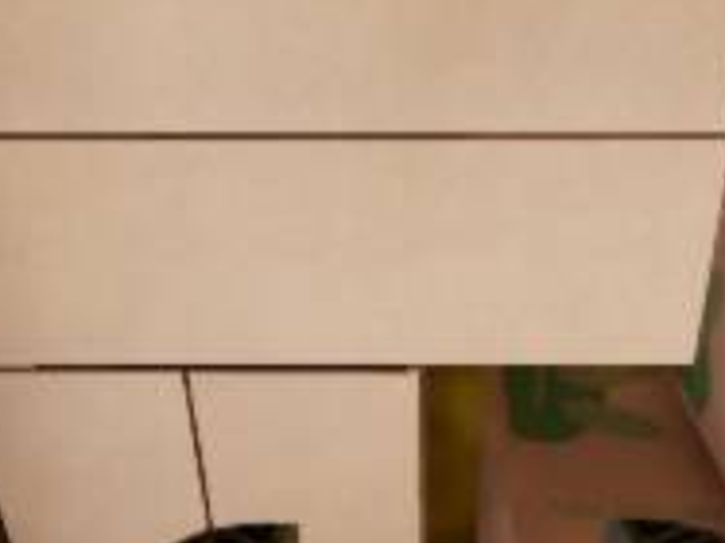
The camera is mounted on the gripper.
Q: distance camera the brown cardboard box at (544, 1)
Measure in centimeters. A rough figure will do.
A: About 14 cm
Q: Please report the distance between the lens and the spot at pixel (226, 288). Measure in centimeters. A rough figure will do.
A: About 17 cm
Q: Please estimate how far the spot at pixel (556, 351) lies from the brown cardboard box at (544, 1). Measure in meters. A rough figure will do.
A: About 0.08 m
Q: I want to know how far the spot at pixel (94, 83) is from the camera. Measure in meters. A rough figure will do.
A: About 0.15 m
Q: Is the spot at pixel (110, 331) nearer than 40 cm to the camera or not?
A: Yes
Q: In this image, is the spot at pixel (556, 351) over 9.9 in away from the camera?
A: No
